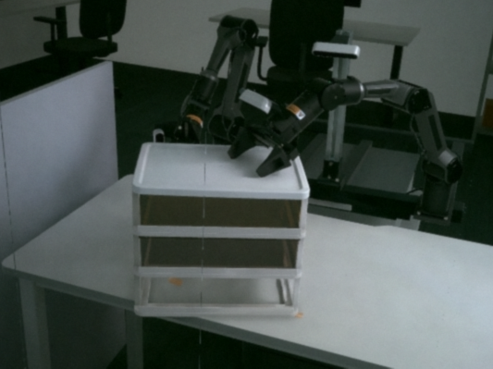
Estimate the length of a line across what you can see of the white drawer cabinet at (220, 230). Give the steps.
True size ≈ 33.4 cm
Opposite edges: (132, 229), (305, 232)
Size in pixels = sqrt((305 - 132)^2 + (232 - 229)^2) = 173 px
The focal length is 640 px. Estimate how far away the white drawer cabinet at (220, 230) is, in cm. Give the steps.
Distance = focal length * true size / size in pixels = 640 * 33.4 / 173 = 123.6 cm
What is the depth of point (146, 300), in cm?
132.2
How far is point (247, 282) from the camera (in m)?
1.426
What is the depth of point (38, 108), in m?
1.659
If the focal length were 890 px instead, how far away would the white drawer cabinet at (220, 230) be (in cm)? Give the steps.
Distance = focal length * true size / size in pixels = 890 * 33.4 / 173 = 171.8 cm
